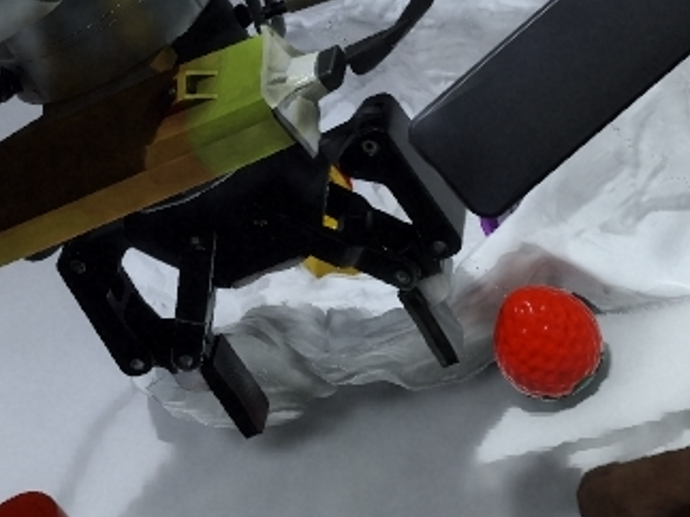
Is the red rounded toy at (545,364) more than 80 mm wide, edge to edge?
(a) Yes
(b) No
b
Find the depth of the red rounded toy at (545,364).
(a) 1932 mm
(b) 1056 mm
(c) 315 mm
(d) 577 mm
b
